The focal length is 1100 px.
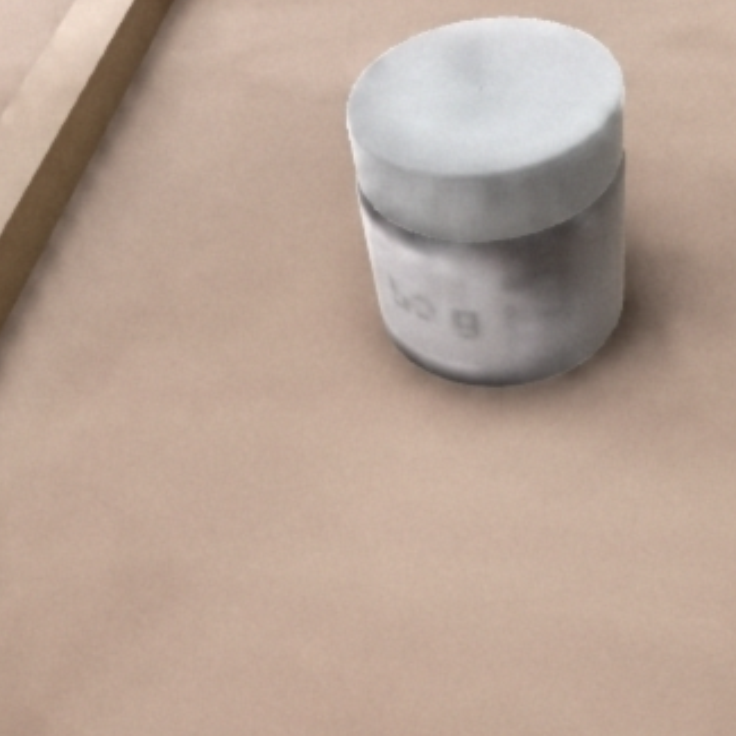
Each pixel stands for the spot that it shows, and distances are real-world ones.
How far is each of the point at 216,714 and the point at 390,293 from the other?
8.5 cm

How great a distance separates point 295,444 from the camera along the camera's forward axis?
0.219 m

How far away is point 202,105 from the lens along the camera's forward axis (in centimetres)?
30.8

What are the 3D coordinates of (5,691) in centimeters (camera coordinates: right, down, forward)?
(-6.4, 5.7, 19.1)

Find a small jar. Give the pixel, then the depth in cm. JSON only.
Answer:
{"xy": [574, 281], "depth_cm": 20.5}

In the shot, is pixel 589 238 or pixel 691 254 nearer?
pixel 589 238

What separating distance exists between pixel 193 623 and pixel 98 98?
0.168 metres

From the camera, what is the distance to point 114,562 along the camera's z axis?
206 millimetres

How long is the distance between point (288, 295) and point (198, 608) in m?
0.080

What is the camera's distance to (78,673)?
192 mm

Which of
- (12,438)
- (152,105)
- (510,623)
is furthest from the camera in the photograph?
(152,105)

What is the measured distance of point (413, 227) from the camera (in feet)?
0.646

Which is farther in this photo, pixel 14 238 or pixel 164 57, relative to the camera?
pixel 164 57

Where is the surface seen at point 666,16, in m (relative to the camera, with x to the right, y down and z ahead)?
(0.081, -0.095, 0.301)

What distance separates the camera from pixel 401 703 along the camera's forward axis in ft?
0.590

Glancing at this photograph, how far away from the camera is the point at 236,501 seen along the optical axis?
0.212m

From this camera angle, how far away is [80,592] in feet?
0.666

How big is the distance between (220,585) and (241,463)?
0.091ft
